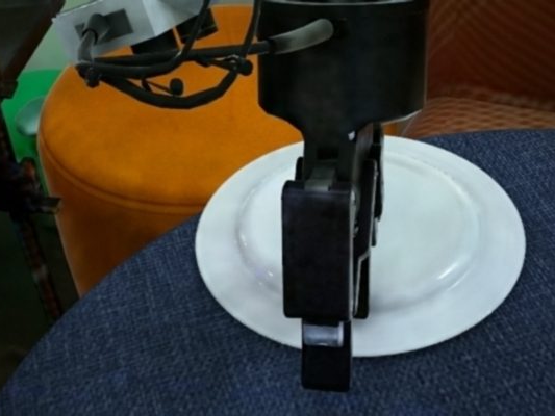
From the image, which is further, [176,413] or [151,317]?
[151,317]

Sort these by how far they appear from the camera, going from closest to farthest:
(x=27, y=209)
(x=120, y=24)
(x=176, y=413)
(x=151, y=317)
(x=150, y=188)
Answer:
1. (x=120, y=24)
2. (x=176, y=413)
3. (x=151, y=317)
4. (x=27, y=209)
5. (x=150, y=188)

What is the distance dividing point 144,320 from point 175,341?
2.4 cm

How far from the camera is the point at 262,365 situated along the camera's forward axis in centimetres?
49.9

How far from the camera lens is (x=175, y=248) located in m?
0.572

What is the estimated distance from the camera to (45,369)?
0.505 m

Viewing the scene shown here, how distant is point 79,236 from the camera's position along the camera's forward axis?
3.863 ft

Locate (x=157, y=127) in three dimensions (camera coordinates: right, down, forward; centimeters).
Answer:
(-14.0, -9.5, 114.3)

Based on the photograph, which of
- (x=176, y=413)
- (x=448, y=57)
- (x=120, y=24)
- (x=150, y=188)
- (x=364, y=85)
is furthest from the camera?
(x=448, y=57)

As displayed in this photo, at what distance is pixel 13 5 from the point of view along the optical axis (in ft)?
2.446

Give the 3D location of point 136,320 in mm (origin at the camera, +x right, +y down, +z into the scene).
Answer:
(-76, 61, 529)

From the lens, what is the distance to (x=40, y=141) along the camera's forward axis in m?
1.204

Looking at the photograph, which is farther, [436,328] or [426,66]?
[436,328]

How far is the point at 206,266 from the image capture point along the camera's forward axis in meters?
0.553

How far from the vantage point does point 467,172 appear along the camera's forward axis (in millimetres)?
603

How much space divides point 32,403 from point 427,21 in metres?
0.268

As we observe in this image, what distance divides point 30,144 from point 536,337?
3.982 feet

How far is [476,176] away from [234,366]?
0.202m

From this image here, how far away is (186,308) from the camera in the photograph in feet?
1.751

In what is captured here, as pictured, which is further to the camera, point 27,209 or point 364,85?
point 27,209

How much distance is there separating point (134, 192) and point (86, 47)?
76.2 cm

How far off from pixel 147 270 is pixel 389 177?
156 mm

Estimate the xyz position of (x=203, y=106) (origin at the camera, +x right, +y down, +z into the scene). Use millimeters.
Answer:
(-89, -122, 1169)
